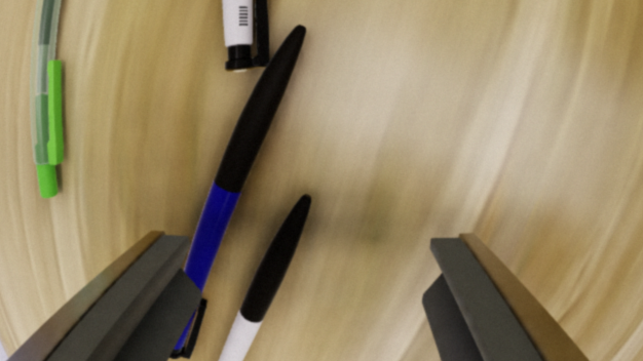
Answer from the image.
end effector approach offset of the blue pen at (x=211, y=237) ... 1.5 cm.
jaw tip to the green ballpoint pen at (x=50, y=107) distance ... 11.5 cm.
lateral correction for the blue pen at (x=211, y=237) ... Left.
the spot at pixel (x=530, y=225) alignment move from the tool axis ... Right by 7.6 cm, up by 0.0 cm.
